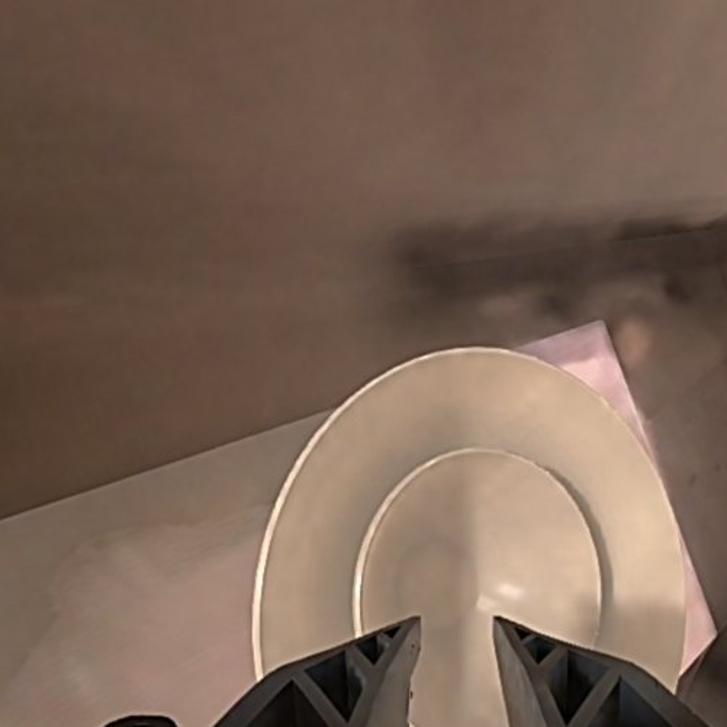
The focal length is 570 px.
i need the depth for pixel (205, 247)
21.7 cm
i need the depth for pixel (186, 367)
22.6 cm
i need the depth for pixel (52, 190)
16.5 cm
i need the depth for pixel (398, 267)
27.0 cm
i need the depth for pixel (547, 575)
20.5 cm
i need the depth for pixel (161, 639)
18.5 cm
